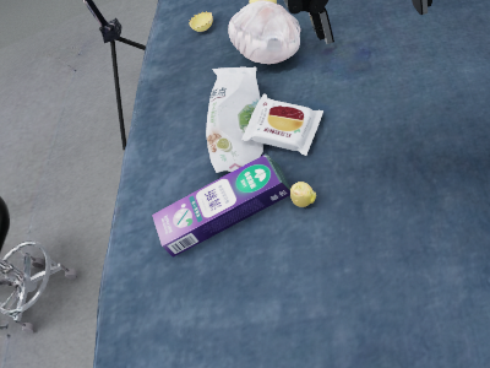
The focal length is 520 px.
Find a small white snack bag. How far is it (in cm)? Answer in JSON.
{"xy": [275, 128], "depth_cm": 73.3}
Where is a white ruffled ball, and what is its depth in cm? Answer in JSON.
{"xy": [262, 25], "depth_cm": 77.8}
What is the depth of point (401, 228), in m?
0.63
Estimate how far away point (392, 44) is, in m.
0.80
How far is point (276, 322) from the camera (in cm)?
60.9
